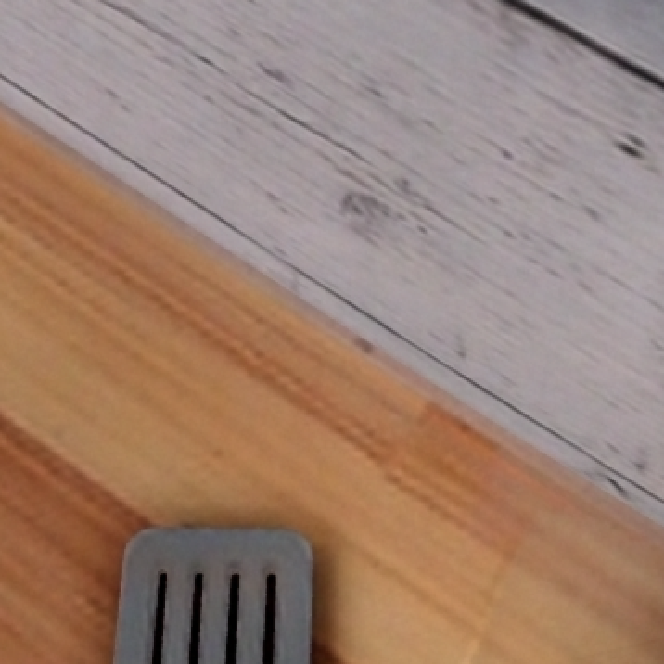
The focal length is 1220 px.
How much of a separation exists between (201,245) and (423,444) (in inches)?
2.36

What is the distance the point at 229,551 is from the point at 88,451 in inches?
1.36

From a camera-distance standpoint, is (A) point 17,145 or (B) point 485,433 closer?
(B) point 485,433

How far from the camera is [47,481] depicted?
8.99 inches

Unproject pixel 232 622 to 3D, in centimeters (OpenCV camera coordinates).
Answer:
(-1.7, 5.0, 22.0)

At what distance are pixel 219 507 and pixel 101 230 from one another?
62mm

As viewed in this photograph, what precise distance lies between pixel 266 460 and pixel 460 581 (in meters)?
0.042

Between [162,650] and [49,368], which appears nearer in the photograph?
[162,650]

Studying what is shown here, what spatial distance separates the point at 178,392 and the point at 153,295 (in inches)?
0.82

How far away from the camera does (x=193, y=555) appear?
0.216 metres

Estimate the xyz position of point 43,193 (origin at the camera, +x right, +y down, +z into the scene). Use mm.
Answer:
(-59, -28, 250)

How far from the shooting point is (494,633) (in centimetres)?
22.0

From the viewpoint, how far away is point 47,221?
0.248 meters

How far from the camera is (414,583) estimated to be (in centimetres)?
22.3

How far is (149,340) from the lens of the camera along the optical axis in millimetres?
239

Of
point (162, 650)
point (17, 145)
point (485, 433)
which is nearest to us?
point (162, 650)

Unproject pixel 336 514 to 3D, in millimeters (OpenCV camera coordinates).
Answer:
(1, 33, 227)

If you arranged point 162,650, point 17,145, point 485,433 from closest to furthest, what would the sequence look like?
1. point 162,650
2. point 485,433
3. point 17,145

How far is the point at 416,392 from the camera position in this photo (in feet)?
0.776

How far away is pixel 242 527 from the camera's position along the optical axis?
226mm

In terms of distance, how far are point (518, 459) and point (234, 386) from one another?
0.182 ft

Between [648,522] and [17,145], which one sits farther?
[17,145]

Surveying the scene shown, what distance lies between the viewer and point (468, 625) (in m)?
0.221
